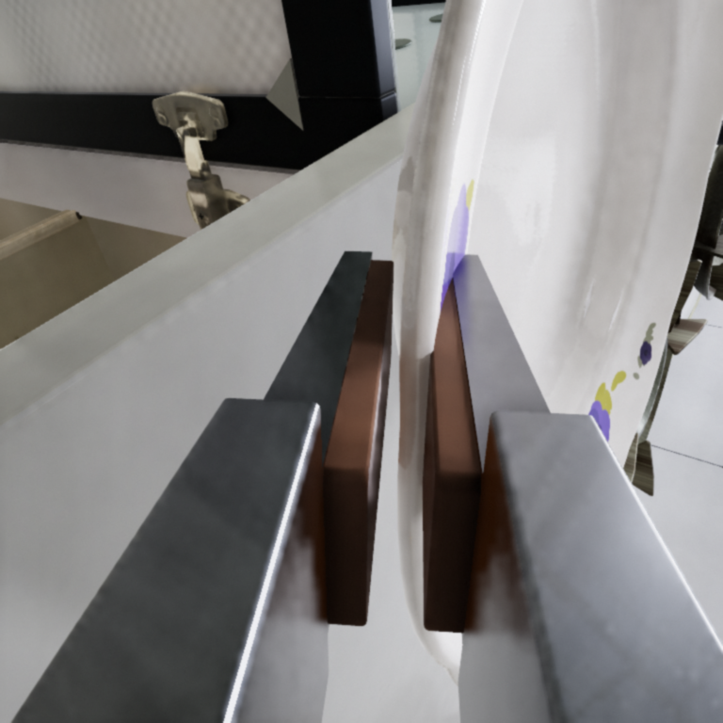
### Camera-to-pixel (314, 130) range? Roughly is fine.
approx. 31 centimeters

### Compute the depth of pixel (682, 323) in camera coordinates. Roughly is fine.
approx. 63 centimeters

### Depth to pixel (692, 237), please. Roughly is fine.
approx. 21 centimeters

